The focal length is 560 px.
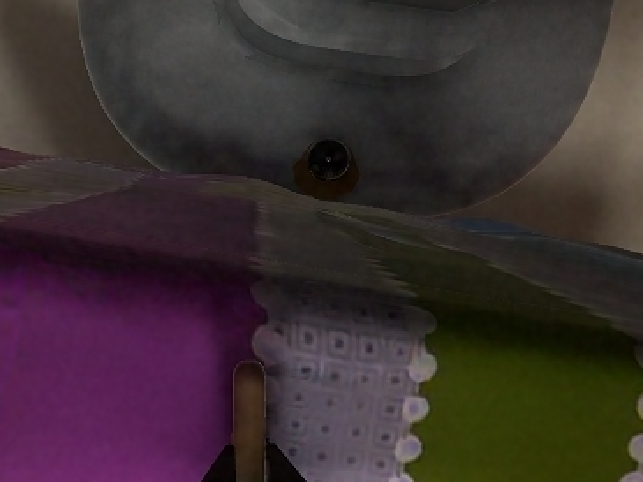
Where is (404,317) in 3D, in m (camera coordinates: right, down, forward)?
(0.016, 0.015, 0.119)

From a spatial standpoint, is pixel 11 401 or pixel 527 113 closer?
pixel 11 401

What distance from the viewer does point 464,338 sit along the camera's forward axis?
12.0 centimetres

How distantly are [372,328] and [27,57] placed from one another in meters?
0.78

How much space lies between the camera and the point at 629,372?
4.99 inches

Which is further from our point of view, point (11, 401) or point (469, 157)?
point (469, 157)

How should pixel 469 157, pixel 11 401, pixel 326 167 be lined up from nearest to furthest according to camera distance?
1. pixel 11 401
2. pixel 326 167
3. pixel 469 157

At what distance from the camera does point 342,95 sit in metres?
0.54

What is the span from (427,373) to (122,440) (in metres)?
0.06

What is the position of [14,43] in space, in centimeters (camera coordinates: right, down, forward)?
(-42.6, -27.7, 71.0)

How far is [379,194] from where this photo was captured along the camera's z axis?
57.6 cm

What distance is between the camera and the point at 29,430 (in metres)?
0.11

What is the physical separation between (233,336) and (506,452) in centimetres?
6.2

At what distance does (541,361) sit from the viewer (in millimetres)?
123

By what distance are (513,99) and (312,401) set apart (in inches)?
20.60

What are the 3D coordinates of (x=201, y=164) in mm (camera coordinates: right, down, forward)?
(-121, -77, 545)

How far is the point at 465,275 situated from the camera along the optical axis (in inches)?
6.64

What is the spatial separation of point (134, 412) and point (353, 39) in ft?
1.35

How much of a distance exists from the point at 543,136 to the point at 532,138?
1.3 cm

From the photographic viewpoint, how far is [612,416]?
0.420ft

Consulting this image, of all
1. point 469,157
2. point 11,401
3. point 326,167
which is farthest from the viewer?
point 469,157

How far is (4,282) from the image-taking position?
0.10m
